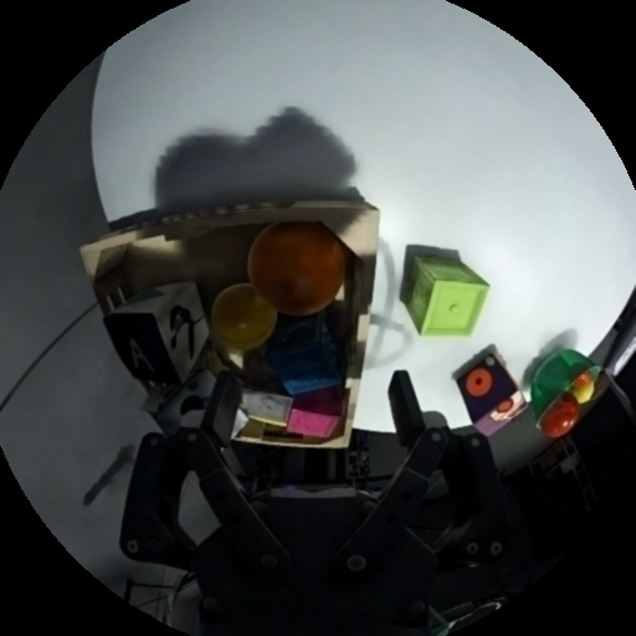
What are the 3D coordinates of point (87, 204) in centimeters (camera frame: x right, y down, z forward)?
(-73.3, -36.2, 42.7)

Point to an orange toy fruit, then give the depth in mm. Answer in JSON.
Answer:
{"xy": [282, 251], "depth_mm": 137}

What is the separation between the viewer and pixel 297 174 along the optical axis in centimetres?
16.7

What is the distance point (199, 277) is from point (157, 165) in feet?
0.410

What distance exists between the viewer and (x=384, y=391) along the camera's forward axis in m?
0.305

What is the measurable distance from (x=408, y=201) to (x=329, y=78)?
12.6cm

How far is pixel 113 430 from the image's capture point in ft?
1.965

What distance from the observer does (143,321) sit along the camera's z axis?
15.1 cm

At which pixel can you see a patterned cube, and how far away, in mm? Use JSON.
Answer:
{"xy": [148, 334], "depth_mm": 158}

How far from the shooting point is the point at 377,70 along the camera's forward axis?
10.9 centimetres

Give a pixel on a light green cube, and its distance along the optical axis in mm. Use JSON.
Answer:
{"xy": [437, 309], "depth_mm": 176}

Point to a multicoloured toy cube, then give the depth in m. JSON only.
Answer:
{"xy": [498, 389], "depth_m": 0.220}

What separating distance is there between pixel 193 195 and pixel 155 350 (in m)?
0.142

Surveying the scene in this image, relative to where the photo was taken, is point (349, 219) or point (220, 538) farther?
point (349, 219)

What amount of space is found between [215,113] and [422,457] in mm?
266

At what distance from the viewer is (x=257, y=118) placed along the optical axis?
13.8 cm

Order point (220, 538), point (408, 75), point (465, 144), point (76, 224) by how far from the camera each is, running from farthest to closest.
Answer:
1. point (76, 224)
2. point (465, 144)
3. point (408, 75)
4. point (220, 538)

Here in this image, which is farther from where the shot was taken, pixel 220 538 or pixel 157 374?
pixel 157 374

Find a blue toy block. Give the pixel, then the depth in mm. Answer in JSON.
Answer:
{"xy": [306, 355], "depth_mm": 198}

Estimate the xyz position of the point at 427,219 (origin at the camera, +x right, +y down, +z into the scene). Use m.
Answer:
(0.097, -0.087, 0.180)

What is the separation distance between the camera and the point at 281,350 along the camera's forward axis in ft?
0.633

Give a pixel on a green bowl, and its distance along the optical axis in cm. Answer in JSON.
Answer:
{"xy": [569, 367], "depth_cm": 20.5}

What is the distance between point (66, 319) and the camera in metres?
0.421
